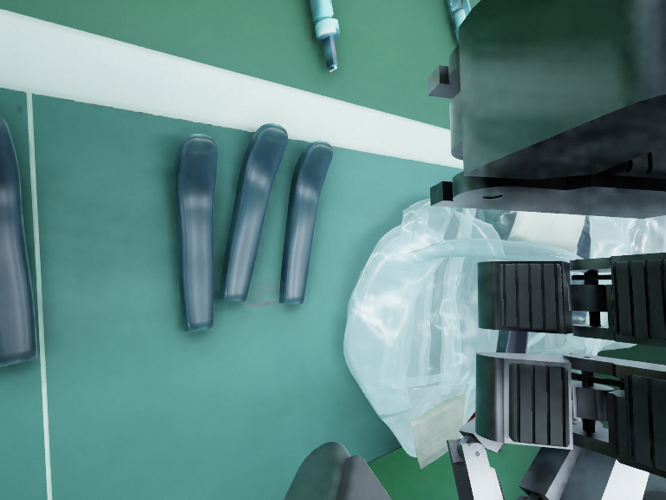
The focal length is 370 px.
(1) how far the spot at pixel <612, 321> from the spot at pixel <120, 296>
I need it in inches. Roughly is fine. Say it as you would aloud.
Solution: ten inches
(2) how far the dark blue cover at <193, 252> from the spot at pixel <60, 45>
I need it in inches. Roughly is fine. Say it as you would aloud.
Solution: five inches
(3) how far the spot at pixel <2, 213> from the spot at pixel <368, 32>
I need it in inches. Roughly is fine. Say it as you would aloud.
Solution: twelve inches
